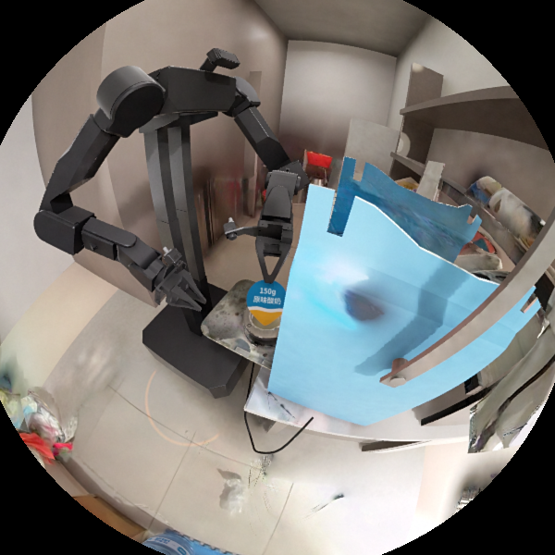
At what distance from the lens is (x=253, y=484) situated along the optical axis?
690mm

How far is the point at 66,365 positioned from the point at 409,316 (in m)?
1.98

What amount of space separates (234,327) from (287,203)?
27.1cm

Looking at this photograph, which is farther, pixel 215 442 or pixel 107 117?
pixel 215 442

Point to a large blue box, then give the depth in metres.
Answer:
[351,319], 0.174 metres

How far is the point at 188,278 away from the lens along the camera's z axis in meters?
0.43

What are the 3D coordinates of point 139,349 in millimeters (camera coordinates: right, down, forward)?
(-964, 509, 1173)

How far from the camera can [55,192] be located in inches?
9.73

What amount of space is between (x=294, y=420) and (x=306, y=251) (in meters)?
0.41

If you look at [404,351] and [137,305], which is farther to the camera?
[137,305]

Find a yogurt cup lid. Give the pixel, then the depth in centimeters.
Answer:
[260,292], 38.0 centimeters

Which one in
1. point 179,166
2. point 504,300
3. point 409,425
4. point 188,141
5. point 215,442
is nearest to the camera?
point 504,300

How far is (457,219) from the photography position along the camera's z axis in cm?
22.3

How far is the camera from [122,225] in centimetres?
94.3

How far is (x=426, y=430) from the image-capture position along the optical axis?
34.0 cm

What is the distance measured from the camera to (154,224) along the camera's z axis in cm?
120.6

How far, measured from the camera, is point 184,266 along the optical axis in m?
0.45

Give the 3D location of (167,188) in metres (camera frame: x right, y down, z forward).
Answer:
(-0.339, -0.275, 0.540)

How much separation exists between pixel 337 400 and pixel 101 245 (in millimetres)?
590
